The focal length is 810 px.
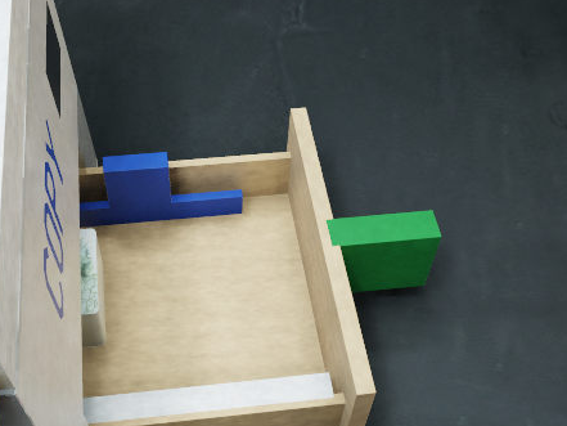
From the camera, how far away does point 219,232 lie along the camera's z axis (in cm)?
32.1

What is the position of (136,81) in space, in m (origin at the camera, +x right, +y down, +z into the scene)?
(-0.069, -0.061, 0.385)

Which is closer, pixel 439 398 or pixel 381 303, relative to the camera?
pixel 439 398

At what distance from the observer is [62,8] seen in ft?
1.379

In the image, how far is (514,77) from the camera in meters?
0.385

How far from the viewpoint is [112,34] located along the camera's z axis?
0.407m

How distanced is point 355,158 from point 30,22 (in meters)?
0.160

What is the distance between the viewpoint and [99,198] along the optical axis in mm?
320

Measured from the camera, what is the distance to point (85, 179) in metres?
0.310

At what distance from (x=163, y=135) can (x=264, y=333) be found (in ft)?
0.378

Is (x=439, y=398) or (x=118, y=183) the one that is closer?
(x=439, y=398)

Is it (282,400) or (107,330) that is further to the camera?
(107,330)

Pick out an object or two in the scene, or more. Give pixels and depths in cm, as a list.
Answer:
- drawer [253, 254]: 31.5 cm

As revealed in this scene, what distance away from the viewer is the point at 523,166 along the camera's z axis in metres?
0.350

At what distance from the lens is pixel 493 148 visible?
0.357 metres

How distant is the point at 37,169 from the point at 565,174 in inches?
8.88

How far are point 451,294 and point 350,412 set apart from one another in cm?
8.2

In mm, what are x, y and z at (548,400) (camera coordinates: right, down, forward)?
(92, 65, 280)
